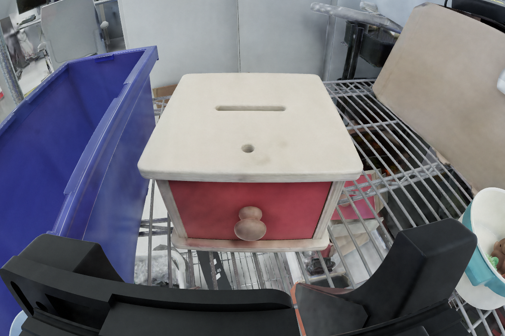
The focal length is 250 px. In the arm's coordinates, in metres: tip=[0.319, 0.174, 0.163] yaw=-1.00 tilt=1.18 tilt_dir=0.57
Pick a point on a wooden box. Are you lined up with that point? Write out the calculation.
Wooden box: pixel (285, 164)
Where the gripper would land, going straight down: (248, 313)
Offset right in the picture ≈ 0.025 m
Offset up in the picture ≈ 0.063 m
Picture right, in the arm's axes = (cos(yaw), sin(yaw)) = (cos(-1.00), sin(-1.00)) = (0.540, -0.841)
Picture up, in the arm's axes = (-sin(yaw), cos(yaw)) = (0.841, 0.540)
Move = offset right × picture right + offset up × picture up = 0.025 × (0.540, -0.841) + 0.063 × (0.841, 0.540) = (0.066, 0.013) m
New position = tip + move = (0.319, 0.174) + (0.066, 0.013) = (0.385, 0.187) m
Length of the move = √(0.066² + 0.013²) = 0.067 m
Lined up (within 0.02 m)? 0.067 ≥ 0.02, so no
